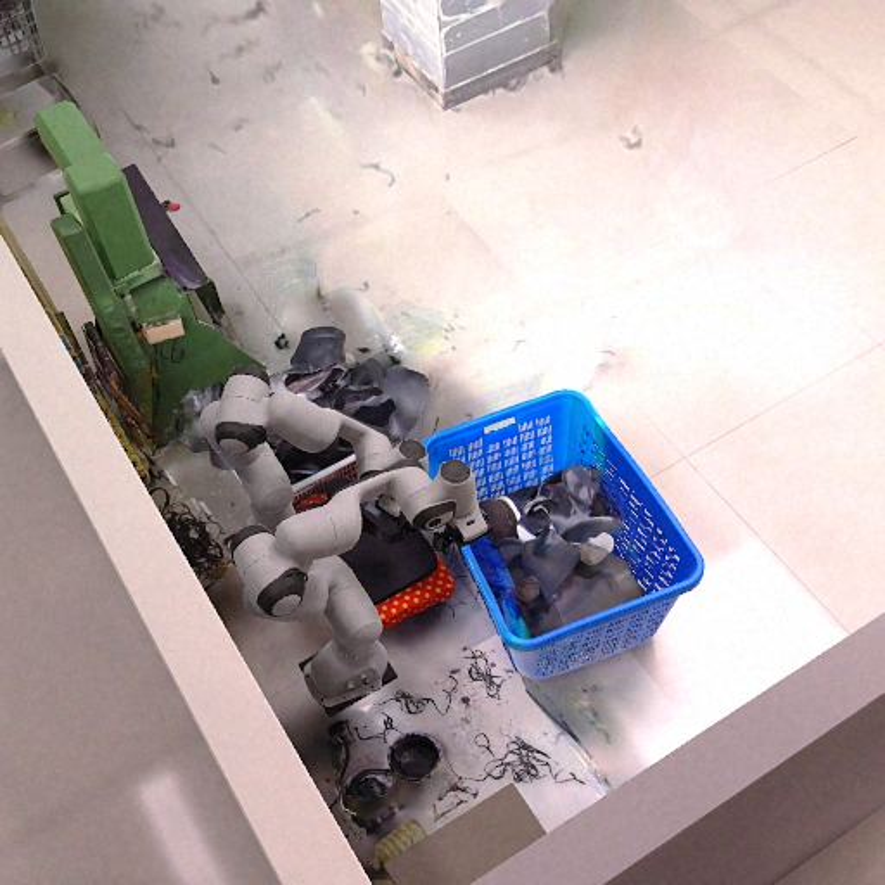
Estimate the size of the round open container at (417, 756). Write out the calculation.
True span ≈ 14.2 cm
Opposite edges: (389, 751), (440, 761)
Apparent span = √((440 - 389)² + (761 - 751)²) = 52 px
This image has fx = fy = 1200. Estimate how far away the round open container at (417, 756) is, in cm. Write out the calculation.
Depth = focal length · true span / apparent span = 1200 · 14.2 / 52 = 327.7 cm
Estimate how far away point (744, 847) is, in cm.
235.5
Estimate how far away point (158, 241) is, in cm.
342.2
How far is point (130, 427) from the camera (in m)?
3.646
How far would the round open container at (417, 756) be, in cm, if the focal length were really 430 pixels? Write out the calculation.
Depth = focal length · true span / apparent span = 430 · 14.2 / 52 = 117.4 cm
